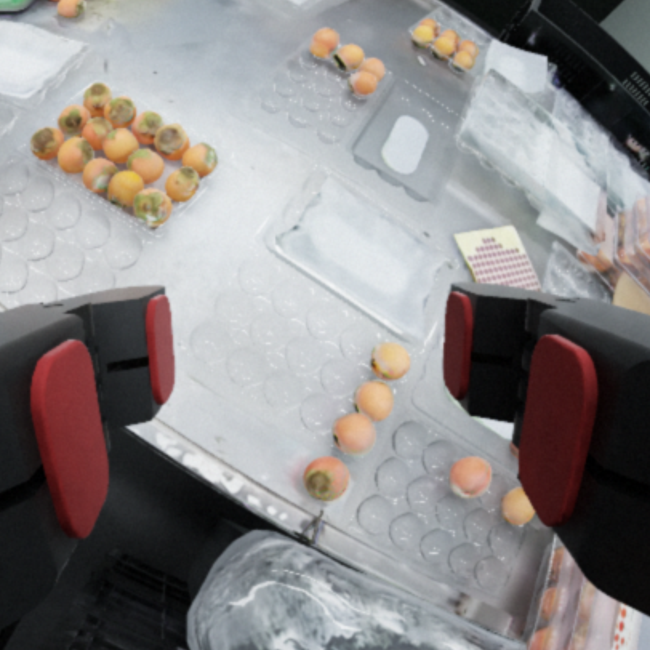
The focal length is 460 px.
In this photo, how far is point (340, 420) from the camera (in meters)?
0.459

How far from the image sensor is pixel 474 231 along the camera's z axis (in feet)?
2.132

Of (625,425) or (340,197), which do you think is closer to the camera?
(625,425)

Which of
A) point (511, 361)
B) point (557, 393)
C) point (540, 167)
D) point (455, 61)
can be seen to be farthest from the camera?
point (455, 61)

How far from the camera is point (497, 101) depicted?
721 millimetres

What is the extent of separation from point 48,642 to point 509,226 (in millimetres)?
837

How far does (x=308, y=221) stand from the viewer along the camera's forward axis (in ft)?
1.773

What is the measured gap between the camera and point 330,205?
0.559m

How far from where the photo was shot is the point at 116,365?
12.7cm

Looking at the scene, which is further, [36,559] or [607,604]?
[607,604]

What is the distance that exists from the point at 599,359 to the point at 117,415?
12.3cm

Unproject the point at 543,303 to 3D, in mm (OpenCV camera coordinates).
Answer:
(53, -6, 102)

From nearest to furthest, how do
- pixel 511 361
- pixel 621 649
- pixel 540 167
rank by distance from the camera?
pixel 511 361 < pixel 621 649 < pixel 540 167

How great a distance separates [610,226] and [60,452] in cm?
91.0

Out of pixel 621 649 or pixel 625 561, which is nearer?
pixel 625 561

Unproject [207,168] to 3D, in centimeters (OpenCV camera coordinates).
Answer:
(-13.7, -18.5, 50.4)

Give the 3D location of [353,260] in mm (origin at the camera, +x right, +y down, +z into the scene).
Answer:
(34, -79, 551)

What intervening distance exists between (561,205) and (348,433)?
1.679ft

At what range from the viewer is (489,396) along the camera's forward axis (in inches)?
5.16

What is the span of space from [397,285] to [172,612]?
680 millimetres

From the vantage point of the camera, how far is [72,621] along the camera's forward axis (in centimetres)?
41.1

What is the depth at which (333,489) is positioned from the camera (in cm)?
42.0

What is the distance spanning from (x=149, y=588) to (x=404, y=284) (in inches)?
31.09
